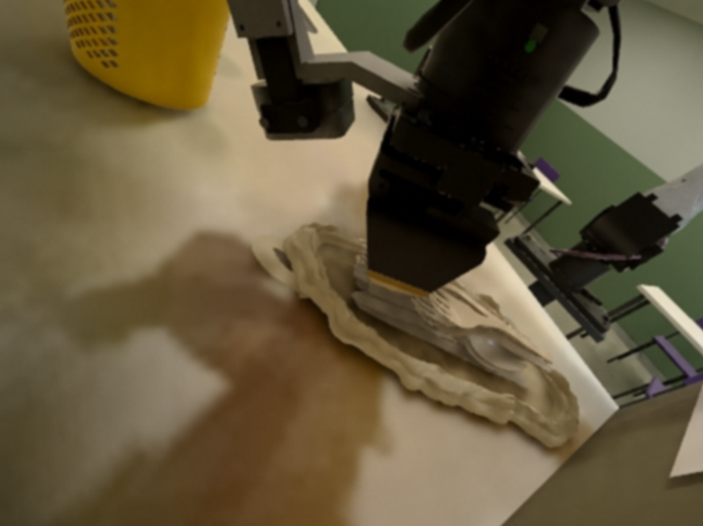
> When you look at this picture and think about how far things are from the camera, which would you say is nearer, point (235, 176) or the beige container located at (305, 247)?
the beige container located at (305, 247)
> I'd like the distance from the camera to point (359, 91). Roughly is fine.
about 24 inches
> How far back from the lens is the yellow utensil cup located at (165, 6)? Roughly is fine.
about 8 inches
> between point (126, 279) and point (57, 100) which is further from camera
point (57, 100)
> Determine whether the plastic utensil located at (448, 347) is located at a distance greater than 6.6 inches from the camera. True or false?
true
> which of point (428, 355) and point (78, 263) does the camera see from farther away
point (428, 355)
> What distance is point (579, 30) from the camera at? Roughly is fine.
about 4 inches
